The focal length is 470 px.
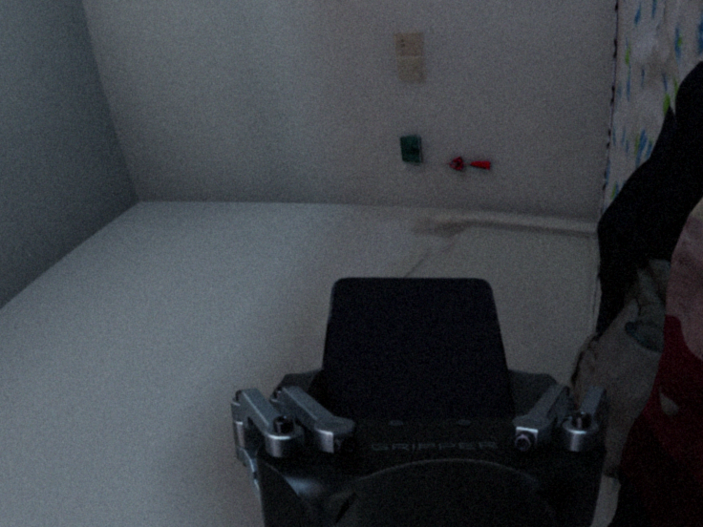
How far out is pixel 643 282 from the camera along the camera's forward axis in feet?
1.532

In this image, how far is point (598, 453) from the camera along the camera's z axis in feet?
0.336

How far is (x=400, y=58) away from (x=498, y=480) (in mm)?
1559

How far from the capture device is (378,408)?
19.6cm

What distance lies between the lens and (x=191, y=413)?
103.7 centimetres

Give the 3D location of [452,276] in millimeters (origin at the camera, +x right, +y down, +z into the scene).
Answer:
(289, 37, 1334)

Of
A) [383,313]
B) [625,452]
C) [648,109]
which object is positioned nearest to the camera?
[383,313]

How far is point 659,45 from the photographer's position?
58.6 centimetres

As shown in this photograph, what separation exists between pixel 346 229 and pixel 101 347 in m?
0.926

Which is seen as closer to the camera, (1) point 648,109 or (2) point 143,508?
(1) point 648,109

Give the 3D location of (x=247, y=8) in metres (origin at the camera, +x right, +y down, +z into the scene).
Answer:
(-0.400, -0.943, 1.554)

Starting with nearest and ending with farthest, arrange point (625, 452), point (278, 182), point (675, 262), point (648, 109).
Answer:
point (675, 262) < point (625, 452) < point (648, 109) < point (278, 182)

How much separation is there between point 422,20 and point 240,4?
0.701 metres

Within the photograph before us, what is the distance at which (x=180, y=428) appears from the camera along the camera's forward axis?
3.289 feet

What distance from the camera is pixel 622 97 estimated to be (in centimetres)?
100.5

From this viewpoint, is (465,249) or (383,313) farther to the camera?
(465,249)

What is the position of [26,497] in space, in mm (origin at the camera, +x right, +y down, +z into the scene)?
(-792, 547, 850)

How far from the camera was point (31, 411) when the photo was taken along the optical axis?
1.108m

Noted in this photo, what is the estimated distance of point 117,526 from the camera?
784 millimetres

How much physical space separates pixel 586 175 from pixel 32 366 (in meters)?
1.934

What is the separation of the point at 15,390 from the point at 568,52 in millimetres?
1997

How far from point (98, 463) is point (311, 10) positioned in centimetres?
150.7

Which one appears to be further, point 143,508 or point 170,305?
point 170,305
